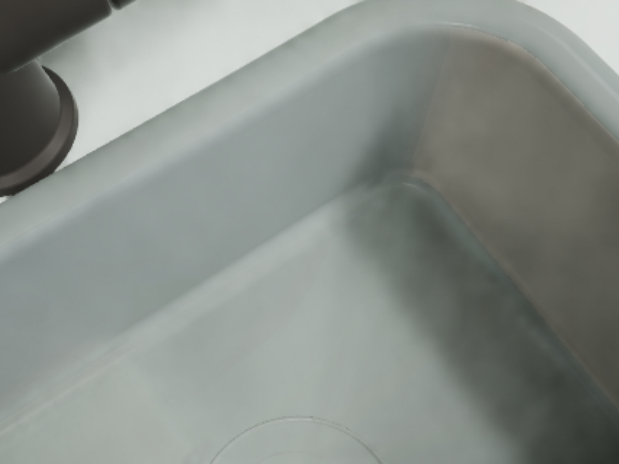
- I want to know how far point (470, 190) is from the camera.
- The camera is 23.9 centimeters from point (470, 190).
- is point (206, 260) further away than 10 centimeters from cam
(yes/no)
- Yes
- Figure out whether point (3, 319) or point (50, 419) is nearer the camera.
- Point (3, 319) sits closer.
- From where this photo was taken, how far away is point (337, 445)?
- Point (337, 445) sits about 22.8 centimeters away.
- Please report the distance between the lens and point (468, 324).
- 23.7 centimeters from the camera.
